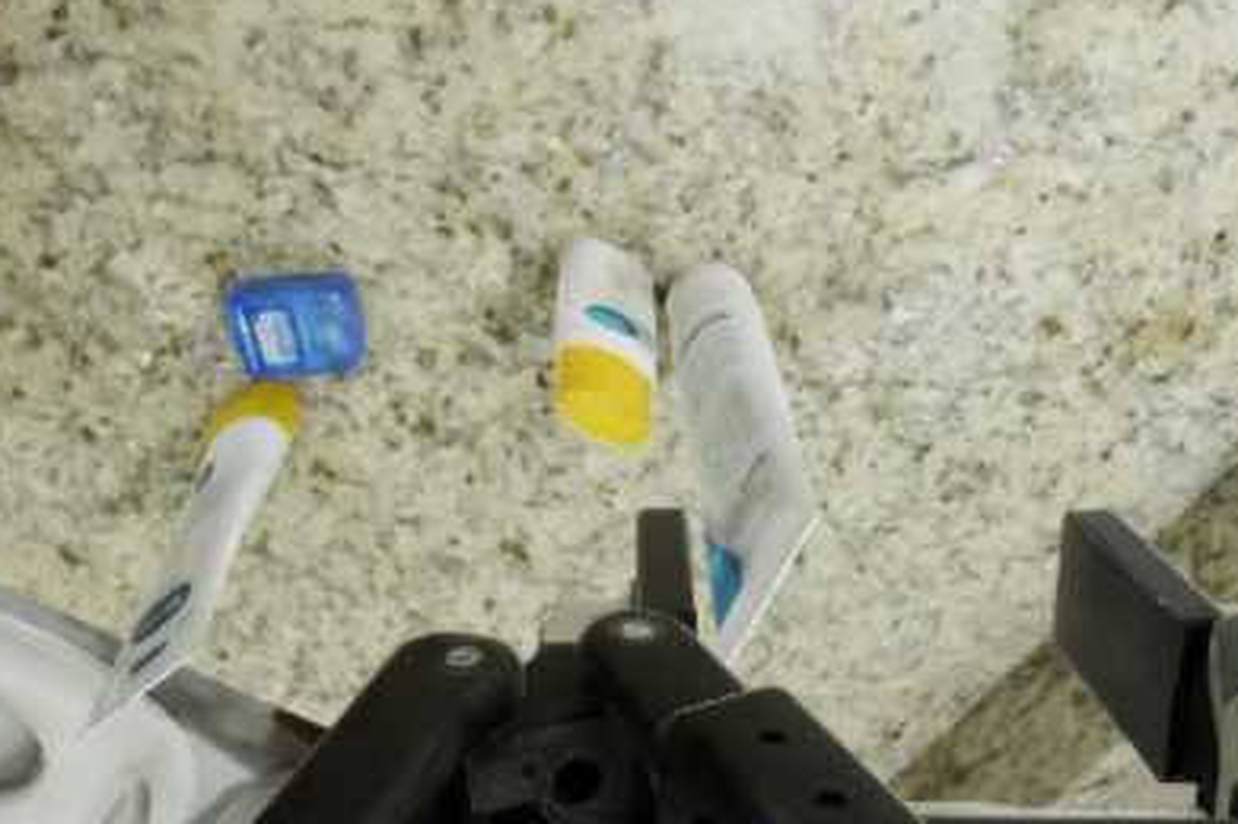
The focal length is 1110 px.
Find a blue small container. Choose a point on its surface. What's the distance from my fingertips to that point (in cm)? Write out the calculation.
Where the fingertips would meet: pixel (864, 557), depth ≈ 17.2 cm
Blue small container: pixel (259, 322), depth ≈ 45.7 cm
Ahead = object depth - fingertip depth = 45.7 - 17.2 = 28.5 cm
Right of the fingertips ≈ -18.6 cm
Down from the fingertips ≈ -4.1 cm
Total distance = √(ahead² + right² + down²) = √(28.5² + (-18.6)² + (-4.1)²) = 34.3 cm
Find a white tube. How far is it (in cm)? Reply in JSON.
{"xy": [147, 641], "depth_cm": 37.8}
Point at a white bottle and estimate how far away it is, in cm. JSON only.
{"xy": [590, 268], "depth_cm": 43.4}
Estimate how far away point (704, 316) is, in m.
0.421
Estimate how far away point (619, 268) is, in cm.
44.5
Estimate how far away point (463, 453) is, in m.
0.509
